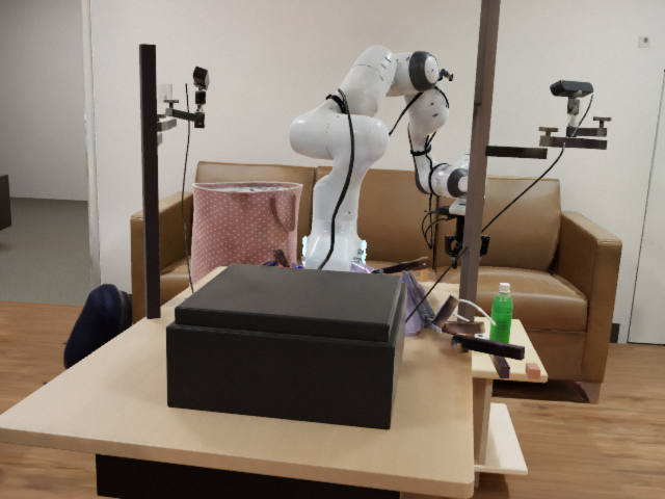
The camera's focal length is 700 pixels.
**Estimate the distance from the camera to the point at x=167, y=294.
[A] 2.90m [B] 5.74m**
[A]

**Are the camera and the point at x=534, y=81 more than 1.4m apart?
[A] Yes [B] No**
[A]

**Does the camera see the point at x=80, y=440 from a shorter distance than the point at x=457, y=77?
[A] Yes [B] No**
[A]

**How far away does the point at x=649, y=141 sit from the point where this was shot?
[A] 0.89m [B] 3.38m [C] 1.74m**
[B]

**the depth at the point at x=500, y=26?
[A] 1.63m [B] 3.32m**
[B]

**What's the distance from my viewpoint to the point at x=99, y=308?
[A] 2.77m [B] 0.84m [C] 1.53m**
[A]

